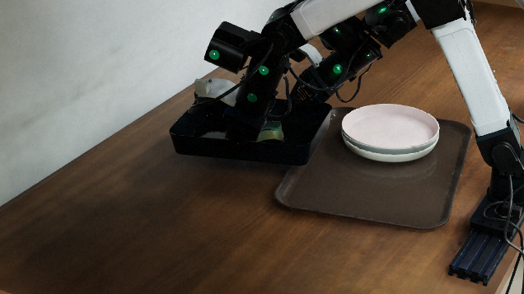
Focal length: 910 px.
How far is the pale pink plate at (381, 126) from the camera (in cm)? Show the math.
Actual size ≈ 18.5 cm
Opposite edges: (341, 126), (438, 126)
Size in the image = 438 - 341 = 97 px
Distance = focal length * actual size / size in the image = 910 * 18.5 / 97 = 173.6 cm
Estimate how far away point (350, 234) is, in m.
1.472
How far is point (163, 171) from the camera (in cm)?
165.2
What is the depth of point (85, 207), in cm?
154.3
